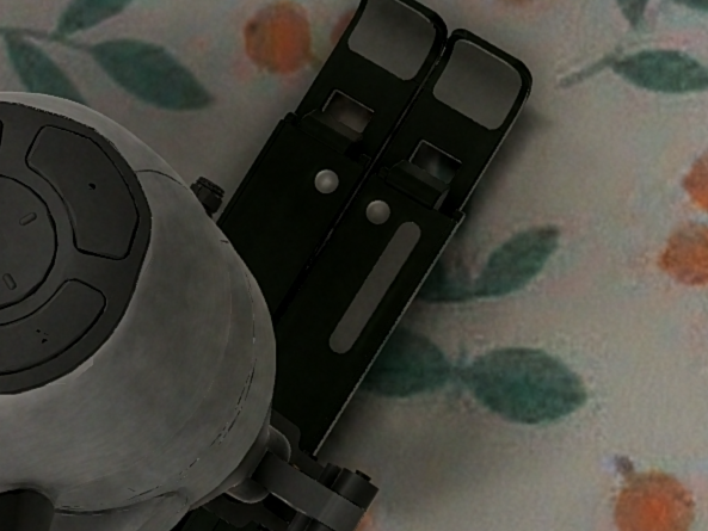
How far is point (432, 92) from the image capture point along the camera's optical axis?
4.124 ft

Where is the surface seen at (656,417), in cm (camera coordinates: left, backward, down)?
(-9.3, -124.2, 4.6)

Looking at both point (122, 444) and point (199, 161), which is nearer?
point (122, 444)

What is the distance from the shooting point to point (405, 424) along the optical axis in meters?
1.250

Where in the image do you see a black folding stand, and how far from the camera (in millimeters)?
[404, 207], 1242 millimeters

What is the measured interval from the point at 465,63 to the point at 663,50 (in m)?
0.063

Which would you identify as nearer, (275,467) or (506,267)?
(275,467)

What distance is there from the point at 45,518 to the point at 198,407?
5.1 cm

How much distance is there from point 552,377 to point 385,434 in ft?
0.178

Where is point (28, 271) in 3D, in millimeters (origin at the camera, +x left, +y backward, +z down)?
(73, -908, 1)

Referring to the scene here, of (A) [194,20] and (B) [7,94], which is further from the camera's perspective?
(A) [194,20]

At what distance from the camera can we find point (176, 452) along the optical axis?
1.015m

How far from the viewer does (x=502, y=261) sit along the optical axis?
4.120 ft

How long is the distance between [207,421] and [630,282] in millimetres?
266

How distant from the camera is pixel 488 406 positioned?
4.095 feet

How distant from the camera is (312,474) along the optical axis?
46.94 inches

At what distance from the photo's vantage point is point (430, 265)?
1238 mm

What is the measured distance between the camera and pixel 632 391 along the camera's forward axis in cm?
124.5
